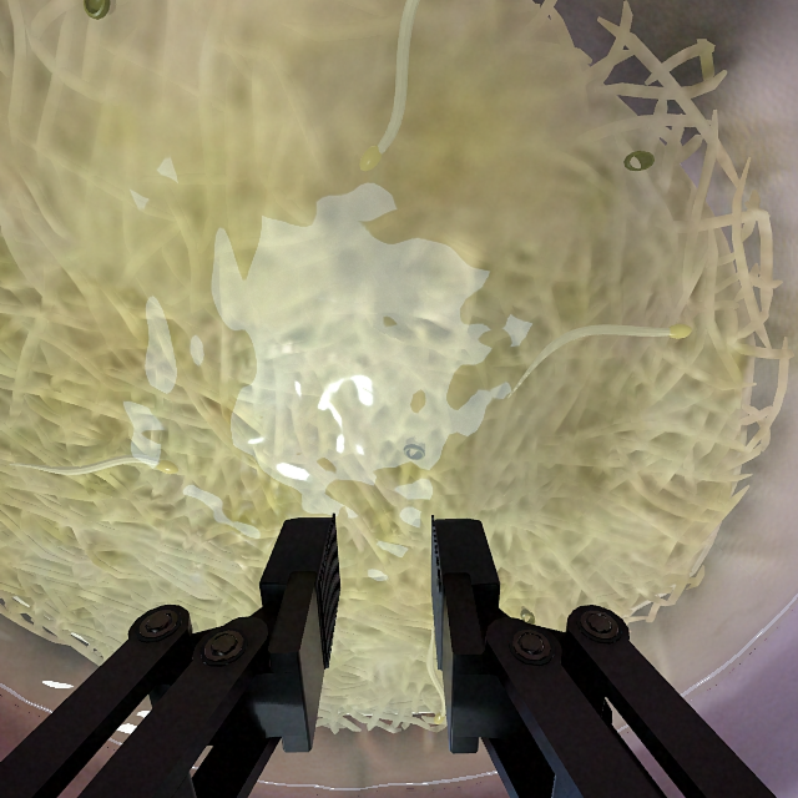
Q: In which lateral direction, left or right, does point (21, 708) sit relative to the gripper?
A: left
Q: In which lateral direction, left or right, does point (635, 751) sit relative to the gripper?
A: right
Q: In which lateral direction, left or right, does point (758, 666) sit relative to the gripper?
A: right
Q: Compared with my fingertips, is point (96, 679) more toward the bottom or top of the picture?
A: Bottom.
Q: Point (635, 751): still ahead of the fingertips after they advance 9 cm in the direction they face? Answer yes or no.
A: No.
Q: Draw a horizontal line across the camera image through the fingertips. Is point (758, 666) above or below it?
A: Below.
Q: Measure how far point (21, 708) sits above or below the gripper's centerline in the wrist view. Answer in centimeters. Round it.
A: down by 11
